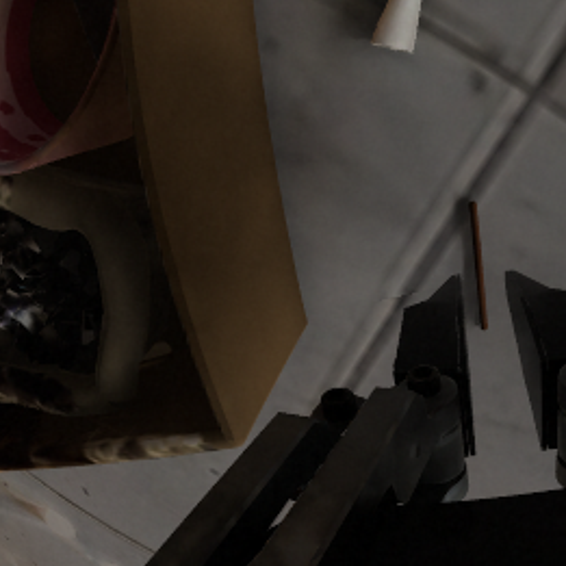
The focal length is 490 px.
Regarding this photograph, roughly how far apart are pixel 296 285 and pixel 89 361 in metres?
0.079

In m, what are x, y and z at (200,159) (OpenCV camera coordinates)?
(-0.019, -0.027, 0.105)

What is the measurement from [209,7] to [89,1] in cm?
6.5

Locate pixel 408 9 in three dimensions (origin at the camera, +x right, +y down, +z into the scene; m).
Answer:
(0.029, -0.073, 0.113)

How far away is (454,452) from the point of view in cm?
6.9

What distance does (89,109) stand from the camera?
10.4 centimetres

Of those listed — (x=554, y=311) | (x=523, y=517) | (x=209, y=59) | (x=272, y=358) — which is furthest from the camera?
(x=272, y=358)

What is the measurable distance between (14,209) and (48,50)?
67mm

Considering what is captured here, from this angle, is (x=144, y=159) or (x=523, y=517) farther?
(x=144, y=159)

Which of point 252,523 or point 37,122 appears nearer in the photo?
point 252,523

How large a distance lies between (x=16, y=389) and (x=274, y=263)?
0.105 m

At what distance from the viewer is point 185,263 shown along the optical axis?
0.098 m

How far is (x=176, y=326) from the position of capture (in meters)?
0.176

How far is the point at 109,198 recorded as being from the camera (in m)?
0.122

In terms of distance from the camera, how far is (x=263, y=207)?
13.8 cm

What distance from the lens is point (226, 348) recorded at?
11.0 centimetres

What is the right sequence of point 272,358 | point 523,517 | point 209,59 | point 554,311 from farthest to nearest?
point 272,358
point 209,59
point 554,311
point 523,517

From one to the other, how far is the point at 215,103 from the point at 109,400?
89 mm

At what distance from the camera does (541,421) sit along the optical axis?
0.074m

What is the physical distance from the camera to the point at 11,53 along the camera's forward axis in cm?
14.7

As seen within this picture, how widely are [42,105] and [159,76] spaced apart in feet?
0.326

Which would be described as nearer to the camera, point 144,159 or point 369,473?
point 369,473

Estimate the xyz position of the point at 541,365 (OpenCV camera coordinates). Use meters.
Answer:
(0.041, 0.014, 0.070)
